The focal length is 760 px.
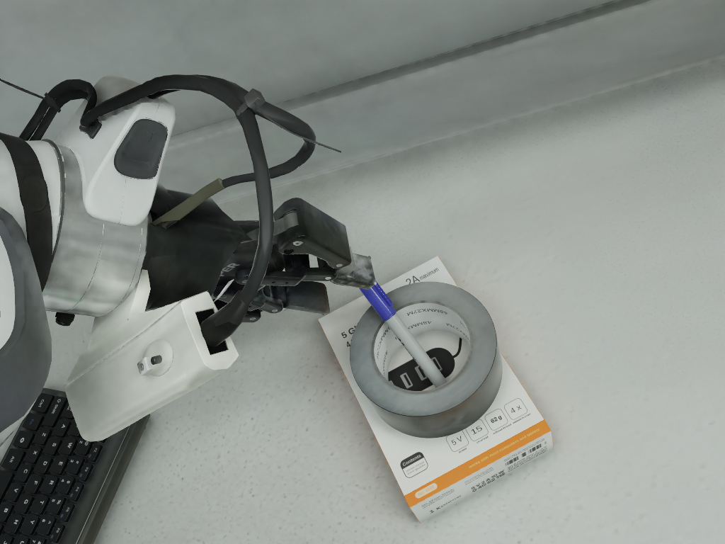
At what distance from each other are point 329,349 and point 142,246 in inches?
13.82

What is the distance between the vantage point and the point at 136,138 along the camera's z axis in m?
0.379

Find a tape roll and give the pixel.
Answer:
[483,378]

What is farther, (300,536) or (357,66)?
(357,66)

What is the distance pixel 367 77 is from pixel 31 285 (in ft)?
1.648

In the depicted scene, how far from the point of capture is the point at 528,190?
76.0 cm

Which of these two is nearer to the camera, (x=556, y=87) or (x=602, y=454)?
(x=602, y=454)

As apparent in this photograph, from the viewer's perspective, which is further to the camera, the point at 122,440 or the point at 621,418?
the point at 122,440

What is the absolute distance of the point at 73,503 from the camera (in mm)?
682

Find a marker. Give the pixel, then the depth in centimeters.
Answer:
(420, 356), 60.5 centimeters

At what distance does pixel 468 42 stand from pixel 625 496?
43.9 centimetres

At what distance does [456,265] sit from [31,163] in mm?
451

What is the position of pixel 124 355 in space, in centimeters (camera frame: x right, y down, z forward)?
(-12.0, 4.2, 38.3)

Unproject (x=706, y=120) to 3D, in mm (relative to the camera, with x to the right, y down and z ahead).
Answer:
(340, -150, 750)

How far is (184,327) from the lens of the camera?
1.140ft

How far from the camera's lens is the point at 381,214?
0.791 m

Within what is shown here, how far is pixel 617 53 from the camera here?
0.761m

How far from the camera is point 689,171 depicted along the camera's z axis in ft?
2.376

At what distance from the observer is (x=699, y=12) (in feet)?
2.406
